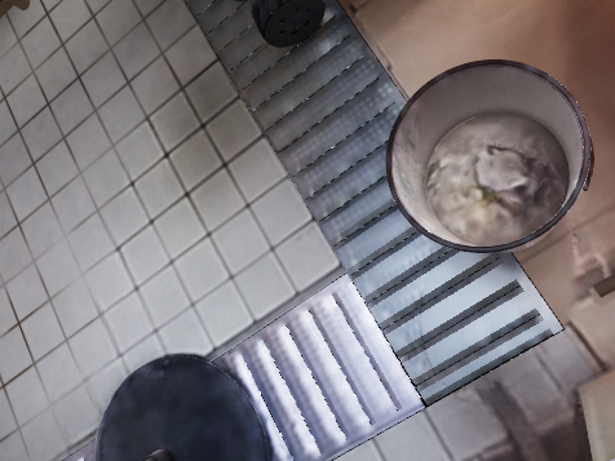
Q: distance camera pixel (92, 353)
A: The z-distance from the camera to pixel (92, 353) is 55.7 inches.
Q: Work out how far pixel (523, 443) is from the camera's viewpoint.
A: Measured from the camera, pixel (523, 443) is 41.1 inches away.
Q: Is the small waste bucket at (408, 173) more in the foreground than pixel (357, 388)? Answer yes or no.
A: Yes
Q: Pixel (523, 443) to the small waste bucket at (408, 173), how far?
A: The direct distance between pixel (523, 443) and the small waste bucket at (408, 173) works out to 19.7 inches.
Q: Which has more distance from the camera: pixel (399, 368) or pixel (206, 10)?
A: Looking at pixel (206, 10) and pixel (399, 368), the one further back is pixel (206, 10).
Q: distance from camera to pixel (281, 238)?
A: The range from the camera to pixel (281, 238) is 50.0 inches.
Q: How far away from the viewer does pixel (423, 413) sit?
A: The distance from the camera to pixel (423, 413) is 43.9 inches.
